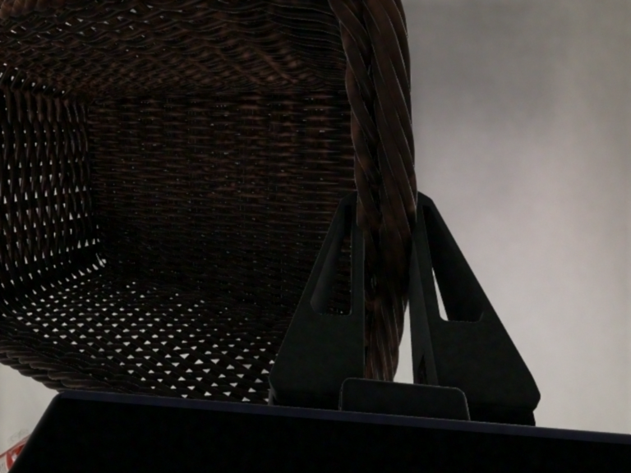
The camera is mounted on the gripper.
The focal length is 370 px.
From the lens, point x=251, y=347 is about 0.20 m away.
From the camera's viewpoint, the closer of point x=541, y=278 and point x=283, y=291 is point x=541, y=278.
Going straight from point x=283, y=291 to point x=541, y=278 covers 0.14 m.
